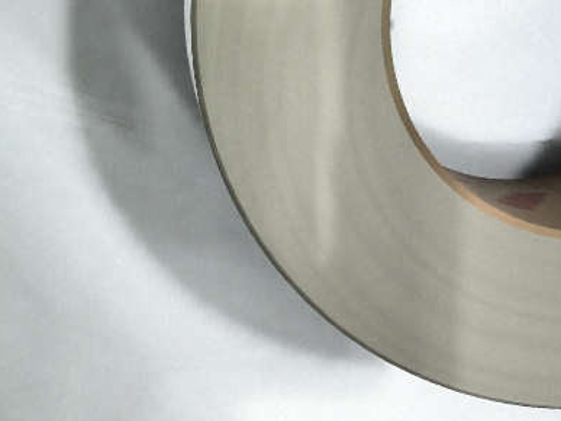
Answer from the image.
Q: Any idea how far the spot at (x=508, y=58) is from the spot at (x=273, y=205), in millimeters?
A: 78 mm.
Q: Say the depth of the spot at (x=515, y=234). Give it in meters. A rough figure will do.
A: 0.20 m.
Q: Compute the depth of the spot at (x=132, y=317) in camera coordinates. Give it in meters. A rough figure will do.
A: 0.24 m.
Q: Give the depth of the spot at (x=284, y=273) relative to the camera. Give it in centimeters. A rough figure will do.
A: 19 cm.
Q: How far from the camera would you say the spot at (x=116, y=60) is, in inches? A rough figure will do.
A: 9 in.
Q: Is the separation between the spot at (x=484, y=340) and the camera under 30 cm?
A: Yes.
